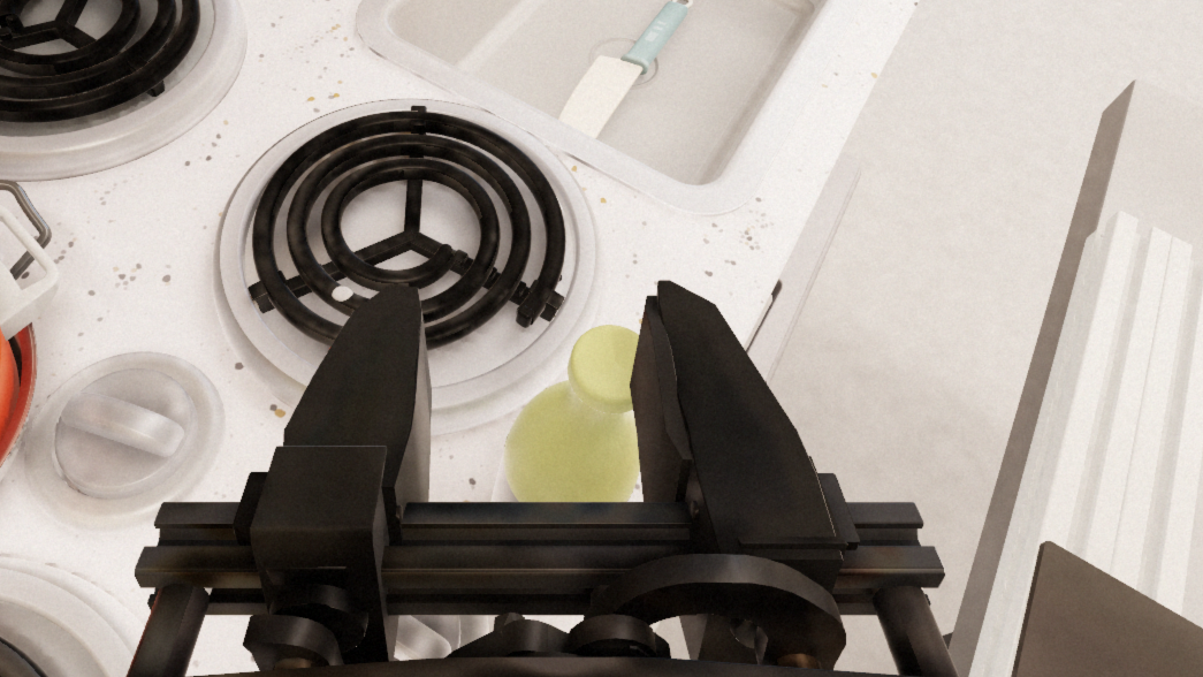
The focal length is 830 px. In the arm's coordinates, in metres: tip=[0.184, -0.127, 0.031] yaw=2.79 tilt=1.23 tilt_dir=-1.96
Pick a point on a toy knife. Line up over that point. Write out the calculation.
Toy knife: at (589, 94)
Spot straight below the gripper: (486, 527)
Error right in the picture ≈ 0.053 m
Error up in the picture ≈ 0.240 m
Picture right, in the arm's axes = (cos(yaw), sin(yaw)) = (cos(2.79), sin(2.79)) = (-0.939, 0.344)
Picture up, in the arm's axes = (-sin(yaw), cos(yaw)) = (-0.344, -0.939)
Move = error right × picture right + error up × picture up = 0.053 × (-0.939, 0.344) + 0.240 × (-0.344, -0.939) = (-0.132, -0.207) m
Goal = tip + move = (0.184, -0.127) + (-0.132, -0.207) = (0.052, -0.334) m
Length of the move = √((-0.132)² + (-0.207)²) = 0.246 m
Lined up already (within 0.02 m)? 0.246 ≥ 0.02, so no
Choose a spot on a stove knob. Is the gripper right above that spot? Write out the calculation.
Stove knob: at (152, 412)
Spot straight below the gripper: (486, 527)
Error right in the picture ≈ -0.095 m
Error up in the picture ≈ 0.023 m
Picture right, in the arm's axes = (cos(yaw), sin(yaw)) = (cos(2.79), sin(2.79)) = (-0.939, 0.344)
Picture up, in the arm's axes = (-sin(yaw), cos(yaw)) = (-0.344, -0.939)
Move = error right × picture right + error up × picture up = -0.095 × (-0.939, 0.344) + 0.023 × (-0.344, -0.939) = (0.081, -0.054) m
Goal = tip + move = (0.184, -0.127) + (0.081, -0.054) = (0.265, -0.181) m
Length of the move = √(0.081² + (-0.054)²) = 0.097 m
Lined up (within 0.02 m)? 0.097 ≥ 0.02, so no
